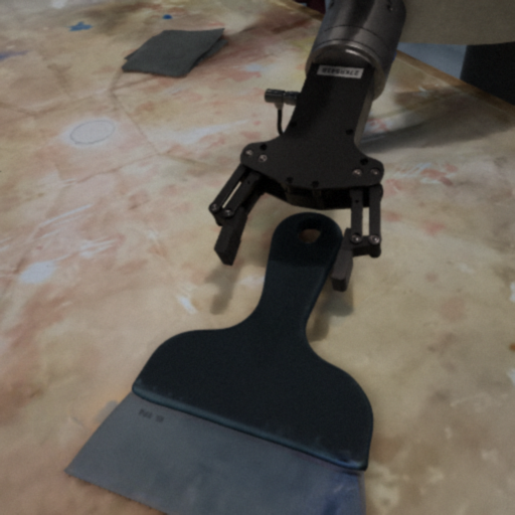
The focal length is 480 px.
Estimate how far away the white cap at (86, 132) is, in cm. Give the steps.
Actual size ≈ 5.1 cm
Edge pixels: (69, 137), (114, 126)
Size in the image = √((114 - 69)² + (137 - 126)²) = 46 px
Distance = focal length · actual size / size in the image = 480 · 5.1 / 46 = 53.2 cm
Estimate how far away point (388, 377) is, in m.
0.295
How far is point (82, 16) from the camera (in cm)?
84.1
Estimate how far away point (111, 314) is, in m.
0.351
